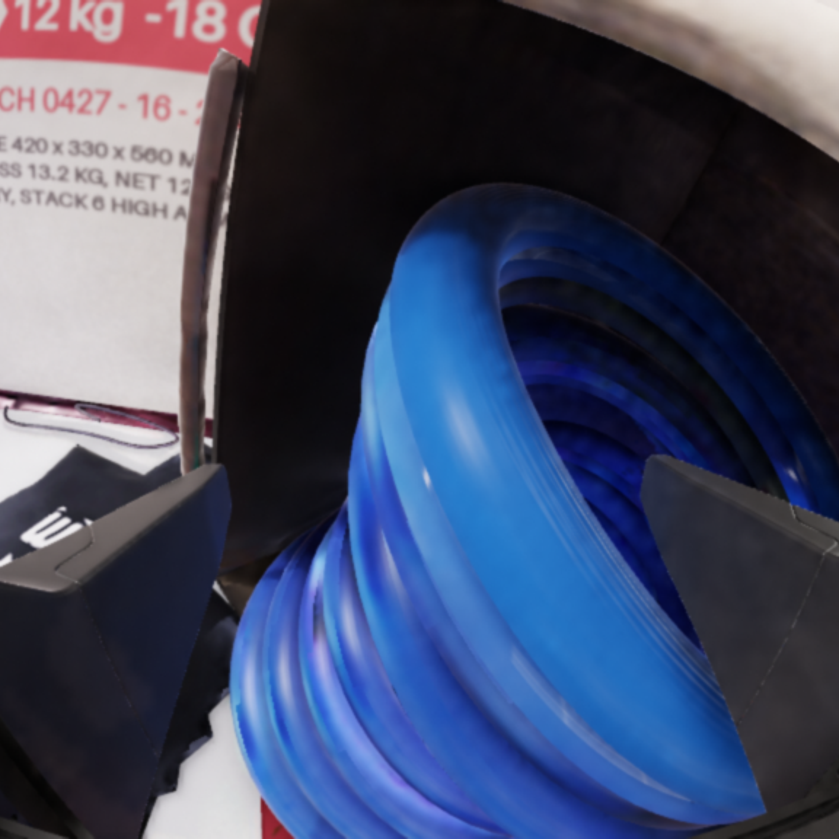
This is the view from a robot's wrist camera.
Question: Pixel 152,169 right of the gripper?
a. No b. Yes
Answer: a

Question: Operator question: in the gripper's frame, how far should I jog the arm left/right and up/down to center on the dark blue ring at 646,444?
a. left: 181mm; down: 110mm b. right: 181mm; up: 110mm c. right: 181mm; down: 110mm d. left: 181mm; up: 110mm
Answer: c

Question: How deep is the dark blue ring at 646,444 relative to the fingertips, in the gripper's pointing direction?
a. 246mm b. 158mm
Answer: a

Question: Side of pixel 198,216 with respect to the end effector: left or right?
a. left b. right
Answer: a

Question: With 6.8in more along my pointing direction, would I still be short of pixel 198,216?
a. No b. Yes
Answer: a

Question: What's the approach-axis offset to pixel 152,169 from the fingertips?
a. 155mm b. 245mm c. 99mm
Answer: b

